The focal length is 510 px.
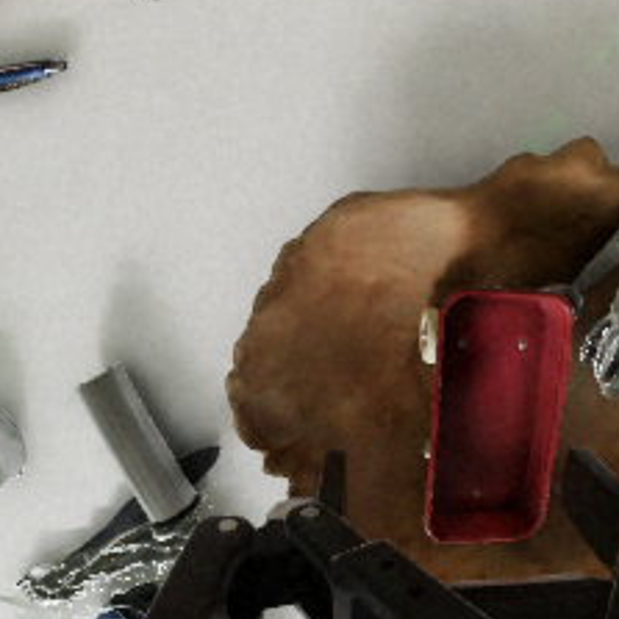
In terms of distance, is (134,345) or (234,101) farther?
(134,345)

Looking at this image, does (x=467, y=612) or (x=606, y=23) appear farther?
(x=606, y=23)

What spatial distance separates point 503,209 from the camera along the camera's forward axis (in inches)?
7.09

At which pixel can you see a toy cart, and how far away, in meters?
[498, 451], 0.190 meters

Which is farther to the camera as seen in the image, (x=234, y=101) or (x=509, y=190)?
(x=234, y=101)

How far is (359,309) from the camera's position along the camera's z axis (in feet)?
0.65

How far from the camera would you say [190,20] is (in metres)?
0.21

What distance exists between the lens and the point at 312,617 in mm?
102

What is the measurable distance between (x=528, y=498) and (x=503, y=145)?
0.15 meters

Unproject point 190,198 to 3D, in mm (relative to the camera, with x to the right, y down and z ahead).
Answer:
(-55, -52, 229)

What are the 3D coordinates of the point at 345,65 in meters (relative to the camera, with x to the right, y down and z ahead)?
(0.013, -0.107, 0.207)

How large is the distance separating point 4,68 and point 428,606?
285 millimetres

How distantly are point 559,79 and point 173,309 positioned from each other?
206 millimetres

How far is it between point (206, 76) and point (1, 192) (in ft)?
0.41

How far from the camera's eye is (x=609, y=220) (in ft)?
0.58

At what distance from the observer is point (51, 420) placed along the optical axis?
267 millimetres

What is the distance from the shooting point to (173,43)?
21.3 cm

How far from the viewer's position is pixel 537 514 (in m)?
0.18
